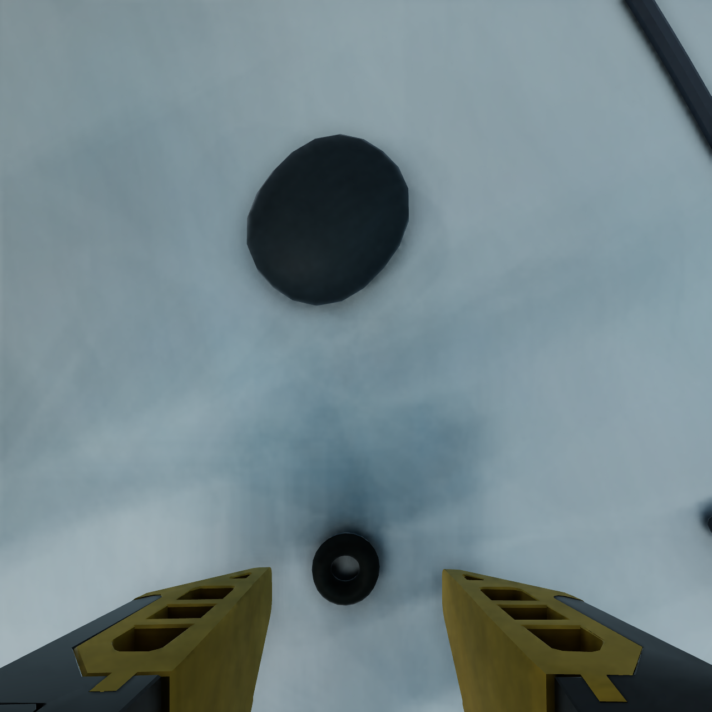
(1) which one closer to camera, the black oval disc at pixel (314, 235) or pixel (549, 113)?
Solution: The black oval disc at pixel (314, 235).
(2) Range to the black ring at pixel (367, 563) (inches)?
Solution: 4 inches.
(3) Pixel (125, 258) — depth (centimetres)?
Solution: 12 centimetres.
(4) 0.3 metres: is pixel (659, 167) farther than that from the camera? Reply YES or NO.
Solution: NO.
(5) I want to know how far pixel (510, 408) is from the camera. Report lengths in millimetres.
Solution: 120 millimetres.
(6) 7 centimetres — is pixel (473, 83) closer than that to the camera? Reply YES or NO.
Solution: NO.
